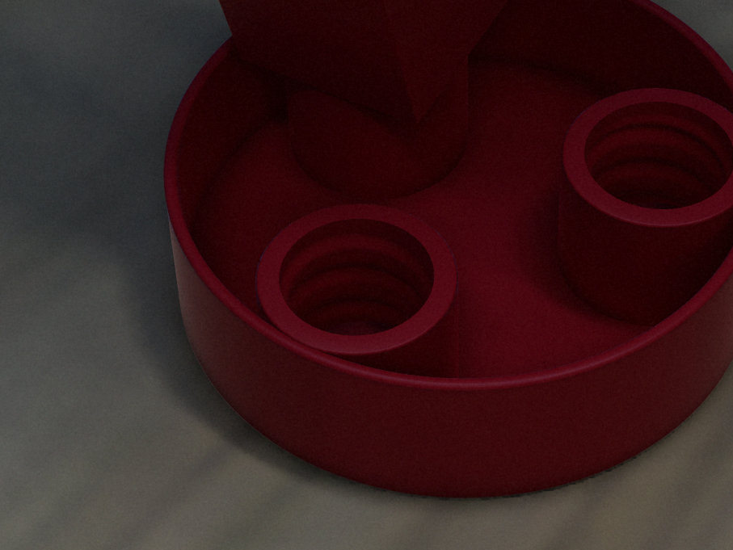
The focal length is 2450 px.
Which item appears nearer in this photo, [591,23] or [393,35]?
[393,35]

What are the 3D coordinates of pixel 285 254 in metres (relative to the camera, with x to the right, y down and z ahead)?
(-0.013, -0.003, 0.399)

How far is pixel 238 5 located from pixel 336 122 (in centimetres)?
3.1

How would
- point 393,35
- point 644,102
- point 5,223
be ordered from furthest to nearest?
point 5,223, point 644,102, point 393,35

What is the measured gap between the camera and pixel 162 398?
419mm

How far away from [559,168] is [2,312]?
0.339ft

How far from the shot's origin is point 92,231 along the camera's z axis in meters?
0.445

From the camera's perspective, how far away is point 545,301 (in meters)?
0.424

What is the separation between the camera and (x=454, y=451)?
1.288 ft

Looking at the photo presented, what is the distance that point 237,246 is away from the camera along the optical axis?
43.5cm

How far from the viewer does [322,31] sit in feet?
1.320

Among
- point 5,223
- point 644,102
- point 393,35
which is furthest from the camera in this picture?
point 5,223

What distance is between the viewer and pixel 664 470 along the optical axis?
15.95 inches

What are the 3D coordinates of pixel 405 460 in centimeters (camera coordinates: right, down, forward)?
(0.6, 3.0, 39.6)

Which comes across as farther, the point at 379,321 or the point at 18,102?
the point at 18,102

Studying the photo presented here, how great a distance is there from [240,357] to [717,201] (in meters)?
0.082

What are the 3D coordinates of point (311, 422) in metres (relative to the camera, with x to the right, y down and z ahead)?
(-0.009, 0.024, 0.398)

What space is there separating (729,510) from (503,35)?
0.351ft

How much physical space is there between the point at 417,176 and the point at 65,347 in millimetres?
70

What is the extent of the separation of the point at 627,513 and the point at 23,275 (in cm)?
11.7

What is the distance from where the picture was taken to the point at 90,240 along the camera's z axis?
443 millimetres

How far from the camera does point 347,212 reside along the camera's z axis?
40.5cm

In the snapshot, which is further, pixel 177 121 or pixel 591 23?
pixel 591 23
